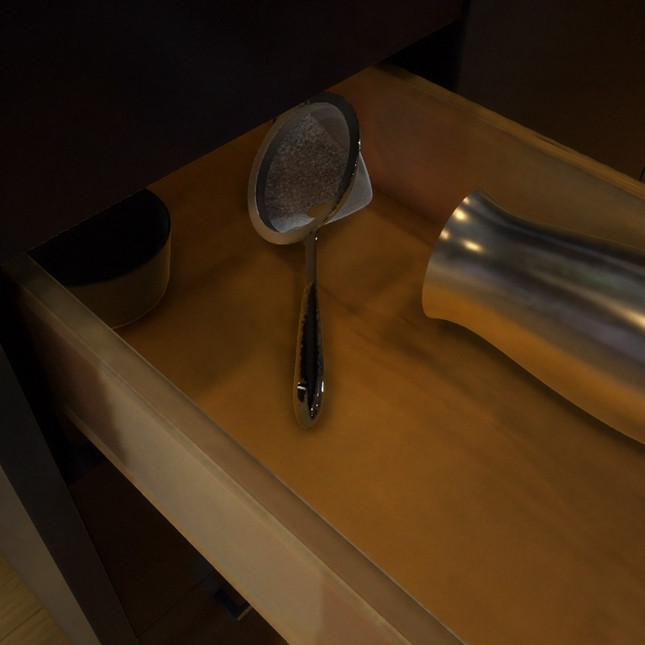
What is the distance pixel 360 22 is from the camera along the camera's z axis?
39.2cm

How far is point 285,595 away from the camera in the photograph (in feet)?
0.99

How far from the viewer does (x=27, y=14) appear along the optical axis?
0.26 metres

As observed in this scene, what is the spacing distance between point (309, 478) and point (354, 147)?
0.19m

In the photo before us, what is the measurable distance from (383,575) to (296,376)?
0.17 metres

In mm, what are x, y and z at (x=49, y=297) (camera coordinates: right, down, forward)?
(-120, -11, 339)

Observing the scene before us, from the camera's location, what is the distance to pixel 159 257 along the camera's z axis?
0.42 m

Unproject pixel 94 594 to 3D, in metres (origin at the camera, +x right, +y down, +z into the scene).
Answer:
(-0.148, 0.176, 0.500)

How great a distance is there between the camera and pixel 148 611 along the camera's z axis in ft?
1.89

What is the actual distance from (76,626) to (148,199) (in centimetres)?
39.0

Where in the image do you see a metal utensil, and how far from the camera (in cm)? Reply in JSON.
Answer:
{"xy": [296, 174], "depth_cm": 52.3}

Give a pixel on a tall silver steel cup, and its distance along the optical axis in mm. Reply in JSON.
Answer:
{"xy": [530, 305], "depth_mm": 372}

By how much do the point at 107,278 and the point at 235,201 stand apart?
0.11 meters

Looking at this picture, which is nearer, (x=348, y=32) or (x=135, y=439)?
(x=135, y=439)

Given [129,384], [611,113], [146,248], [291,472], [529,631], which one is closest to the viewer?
[129,384]

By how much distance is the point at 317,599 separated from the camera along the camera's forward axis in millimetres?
277

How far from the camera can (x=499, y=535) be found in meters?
0.36

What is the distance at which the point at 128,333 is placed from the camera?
1.446ft

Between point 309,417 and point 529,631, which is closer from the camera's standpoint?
point 529,631
